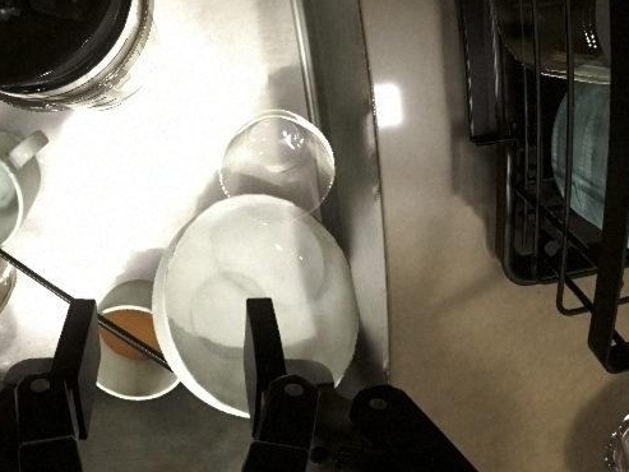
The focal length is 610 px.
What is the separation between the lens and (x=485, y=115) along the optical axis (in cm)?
28.0

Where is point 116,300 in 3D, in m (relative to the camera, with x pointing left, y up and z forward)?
(0.151, -0.050, 0.449)

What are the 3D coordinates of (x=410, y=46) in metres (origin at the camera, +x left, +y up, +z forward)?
(-0.046, 0.085, 0.269)

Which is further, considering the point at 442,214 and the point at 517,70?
the point at 442,214

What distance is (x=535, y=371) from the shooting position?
360 millimetres

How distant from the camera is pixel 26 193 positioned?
0.41m

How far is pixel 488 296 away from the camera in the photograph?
331mm

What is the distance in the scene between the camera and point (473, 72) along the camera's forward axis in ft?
0.89

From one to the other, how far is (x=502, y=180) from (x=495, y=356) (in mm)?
114

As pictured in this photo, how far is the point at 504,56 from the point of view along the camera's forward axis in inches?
10.61

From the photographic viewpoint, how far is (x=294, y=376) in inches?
5.36

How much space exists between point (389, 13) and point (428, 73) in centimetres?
3.3

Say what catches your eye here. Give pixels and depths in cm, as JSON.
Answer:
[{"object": "small glass", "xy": [290, 161], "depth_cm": 46.4}]

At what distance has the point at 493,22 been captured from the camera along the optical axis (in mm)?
261

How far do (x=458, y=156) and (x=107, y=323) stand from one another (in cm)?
28.5

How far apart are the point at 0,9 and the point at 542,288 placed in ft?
1.02
